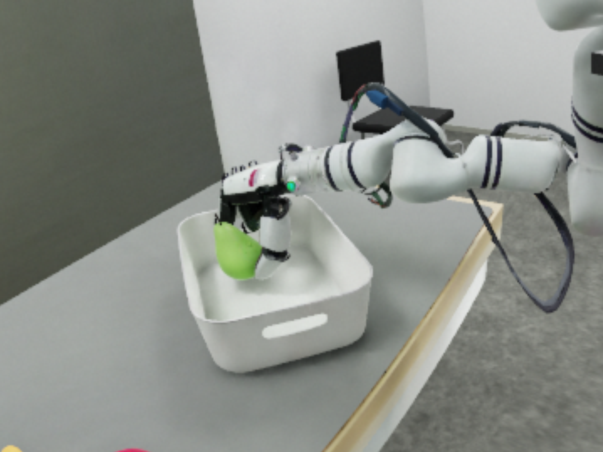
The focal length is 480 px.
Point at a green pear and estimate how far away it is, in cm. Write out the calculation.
Location: (244, 256)
Opposite edges: (220, 267), (242, 232)
Size in pixels = sqrt((242 - 220)^2 + (267 - 232)^2) = 41 px
Physical size ≈ 5.9 cm
Depth = focal length * physical size / size in pixels = 480 * 5.9 / 41 = 69.1 cm
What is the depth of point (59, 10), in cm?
136.4
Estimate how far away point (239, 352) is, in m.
0.521
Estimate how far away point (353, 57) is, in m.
2.391
